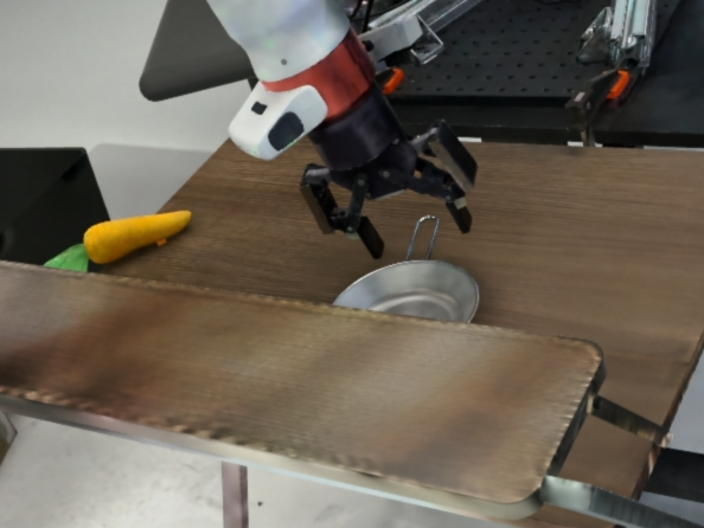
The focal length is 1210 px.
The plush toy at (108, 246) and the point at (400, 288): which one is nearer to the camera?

the point at (400, 288)

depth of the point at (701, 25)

about 129.9 cm

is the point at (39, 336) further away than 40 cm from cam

yes

